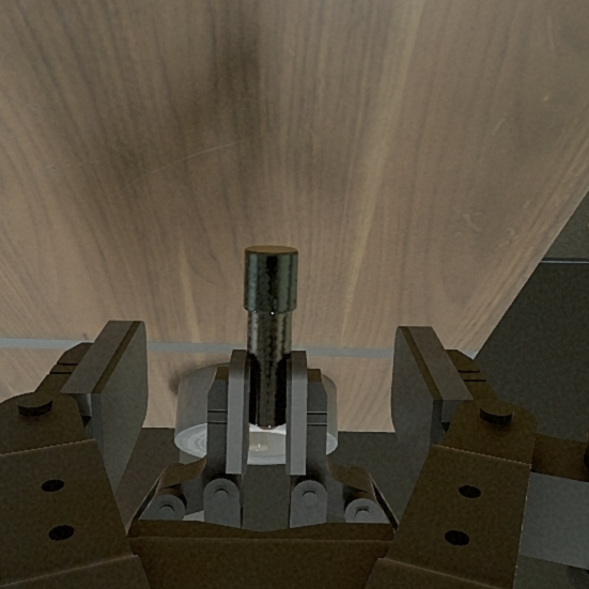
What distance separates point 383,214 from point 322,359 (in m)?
0.215

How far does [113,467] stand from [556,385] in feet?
6.648

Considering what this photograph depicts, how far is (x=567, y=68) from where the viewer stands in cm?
30.4

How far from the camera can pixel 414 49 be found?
0.966ft

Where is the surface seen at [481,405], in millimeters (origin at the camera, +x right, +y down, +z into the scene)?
(28, 17, 112)

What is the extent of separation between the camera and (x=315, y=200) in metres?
0.391

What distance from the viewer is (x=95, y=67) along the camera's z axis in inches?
11.99

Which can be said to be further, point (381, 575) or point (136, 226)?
point (136, 226)

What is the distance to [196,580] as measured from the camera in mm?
77

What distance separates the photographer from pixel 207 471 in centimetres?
25.0

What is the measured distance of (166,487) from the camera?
0.825 feet

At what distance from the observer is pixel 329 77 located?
0.309 m

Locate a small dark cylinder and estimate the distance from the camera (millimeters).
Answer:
(267, 281), 236 millimeters

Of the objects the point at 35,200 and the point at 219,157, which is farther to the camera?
the point at 35,200

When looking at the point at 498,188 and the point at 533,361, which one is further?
the point at 533,361

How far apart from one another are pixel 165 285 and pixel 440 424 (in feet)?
1.235

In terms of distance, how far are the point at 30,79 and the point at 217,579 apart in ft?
0.926

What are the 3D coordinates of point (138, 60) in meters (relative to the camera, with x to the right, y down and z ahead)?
(-0.064, -0.095, 0.301)
